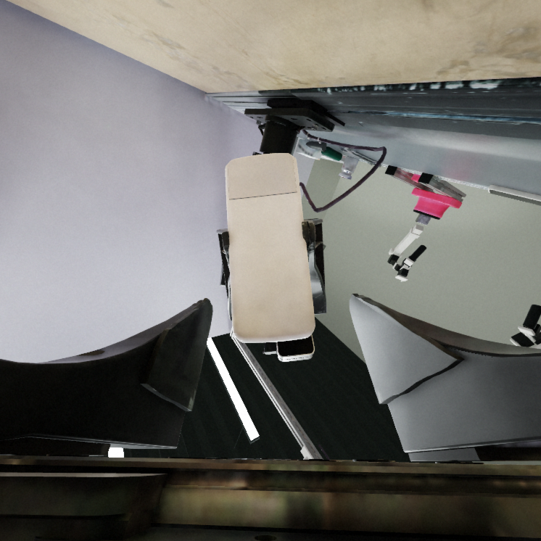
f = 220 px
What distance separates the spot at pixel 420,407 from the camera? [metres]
Estimated at 0.086 meters.
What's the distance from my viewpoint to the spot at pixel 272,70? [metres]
Roughly 0.287 meters from the viewpoint.
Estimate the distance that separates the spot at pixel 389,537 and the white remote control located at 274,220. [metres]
About 0.145 meters apart.
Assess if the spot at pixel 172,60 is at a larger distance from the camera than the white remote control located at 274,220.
Yes
